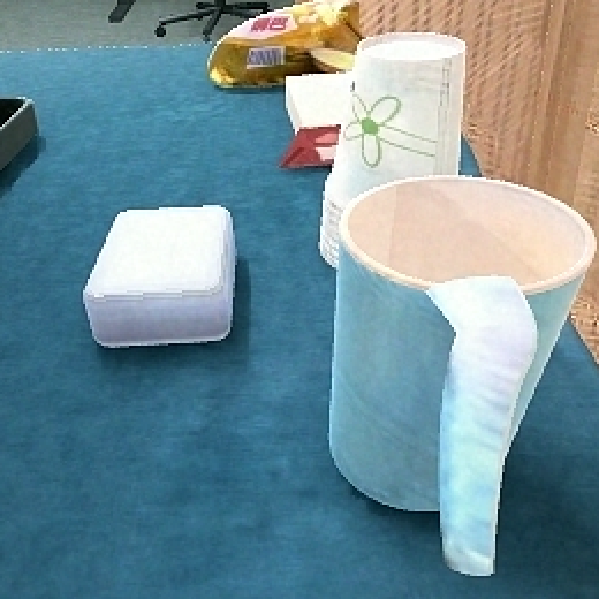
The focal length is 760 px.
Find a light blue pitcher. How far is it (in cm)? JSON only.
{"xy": [404, 425], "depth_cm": 24.5}
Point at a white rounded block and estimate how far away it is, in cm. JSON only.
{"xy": [143, 249], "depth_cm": 38.2}
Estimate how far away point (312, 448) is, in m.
0.297
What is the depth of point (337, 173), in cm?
40.0
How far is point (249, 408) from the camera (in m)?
0.319
